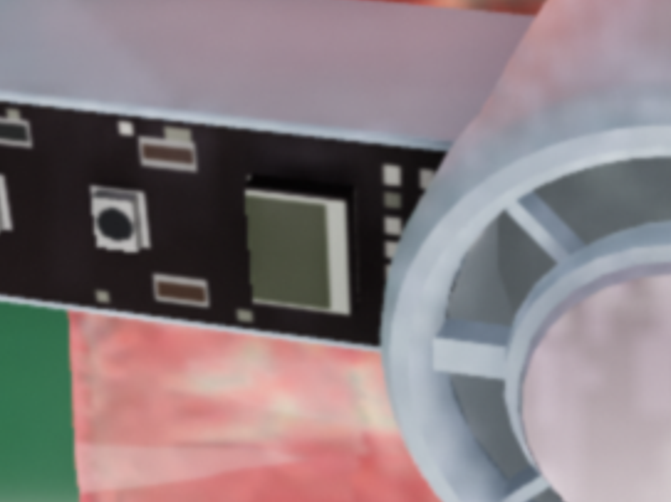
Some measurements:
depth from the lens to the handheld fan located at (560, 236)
About 145mm.
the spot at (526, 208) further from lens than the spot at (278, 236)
No.
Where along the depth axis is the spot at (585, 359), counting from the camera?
About 144mm.
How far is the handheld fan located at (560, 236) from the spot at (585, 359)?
About 11mm.
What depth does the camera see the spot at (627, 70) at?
About 139mm.
